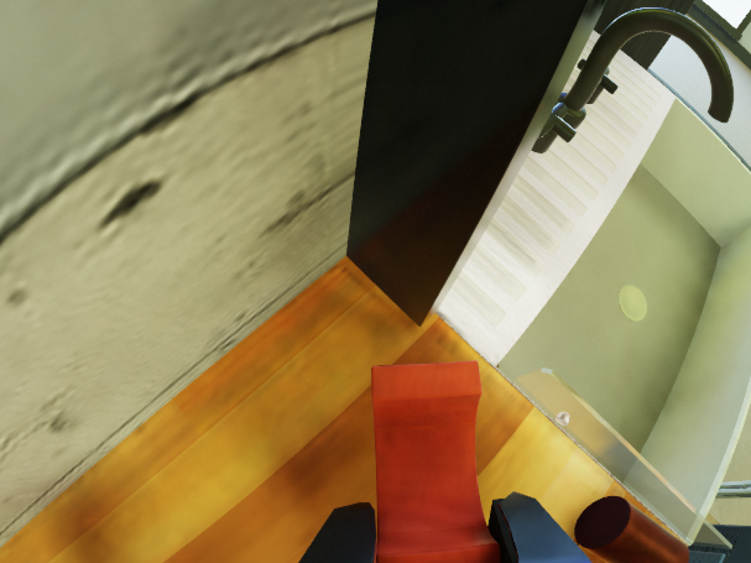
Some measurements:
How far is the dark red cylinder displaced sideways from the gripper fingers? Answer: Right by 7.7 centimeters.
Find the gripper-frame vertical offset from the pointing axis to the dark red cylinder. Answer: Down by 4.5 centimeters.
